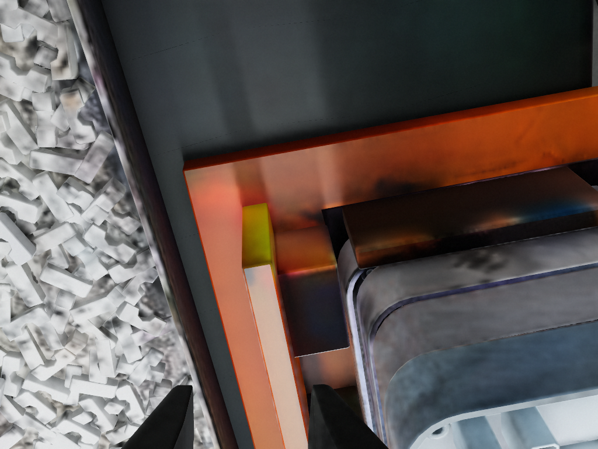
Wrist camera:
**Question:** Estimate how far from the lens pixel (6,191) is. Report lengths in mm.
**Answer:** ~212 mm.

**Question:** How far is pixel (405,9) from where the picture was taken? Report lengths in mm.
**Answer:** ~215 mm.

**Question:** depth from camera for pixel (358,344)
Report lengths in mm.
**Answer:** ~227 mm.

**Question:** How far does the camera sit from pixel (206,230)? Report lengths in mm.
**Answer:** ~234 mm.

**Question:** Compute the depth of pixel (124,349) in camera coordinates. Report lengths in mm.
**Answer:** ~239 mm.

